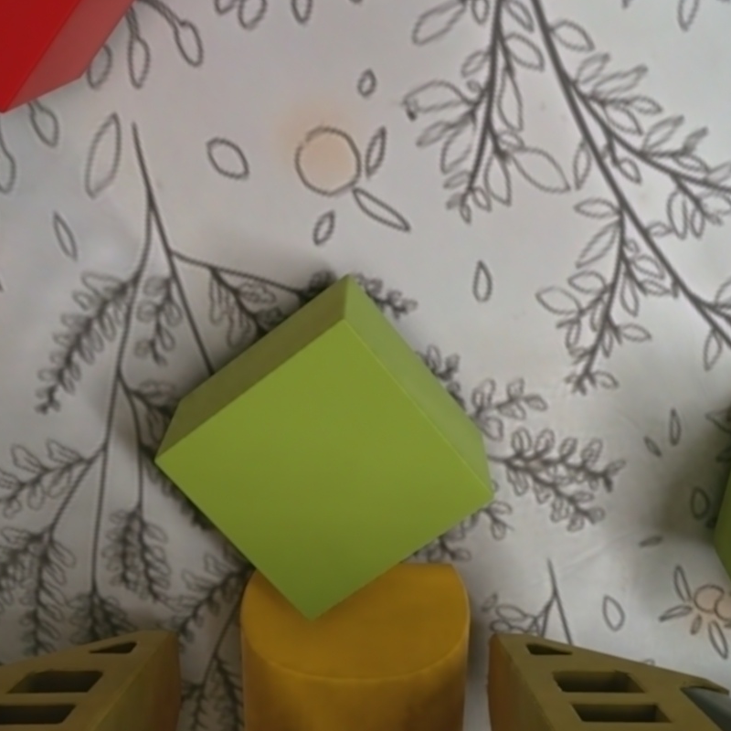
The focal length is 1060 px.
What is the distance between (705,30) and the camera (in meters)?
0.14

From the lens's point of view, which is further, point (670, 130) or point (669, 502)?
point (669, 502)

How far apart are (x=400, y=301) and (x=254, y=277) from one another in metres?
0.02

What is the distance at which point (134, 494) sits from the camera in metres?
0.17

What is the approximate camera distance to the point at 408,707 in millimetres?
145

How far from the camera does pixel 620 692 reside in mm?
141

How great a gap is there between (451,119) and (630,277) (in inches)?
1.35

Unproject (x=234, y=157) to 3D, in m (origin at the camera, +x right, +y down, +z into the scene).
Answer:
(-0.018, -0.029, 0.146)

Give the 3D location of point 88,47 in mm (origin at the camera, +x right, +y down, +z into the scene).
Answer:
(-34, -39, 131)

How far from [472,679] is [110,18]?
0.12 metres

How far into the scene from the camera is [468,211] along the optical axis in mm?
148

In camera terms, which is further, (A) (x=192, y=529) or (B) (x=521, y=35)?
(A) (x=192, y=529)

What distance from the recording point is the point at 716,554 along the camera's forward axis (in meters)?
0.16

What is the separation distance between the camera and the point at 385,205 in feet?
0.49

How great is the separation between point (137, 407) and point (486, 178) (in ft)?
0.20

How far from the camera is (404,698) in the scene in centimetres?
14.4

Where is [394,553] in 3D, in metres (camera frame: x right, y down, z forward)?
(0.004, 0.025, 0.141)

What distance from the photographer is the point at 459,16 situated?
0.14 meters

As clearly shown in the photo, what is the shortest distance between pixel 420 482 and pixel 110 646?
0.05m

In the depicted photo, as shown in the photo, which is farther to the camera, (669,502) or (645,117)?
(669,502)

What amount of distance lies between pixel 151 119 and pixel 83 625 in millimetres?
85
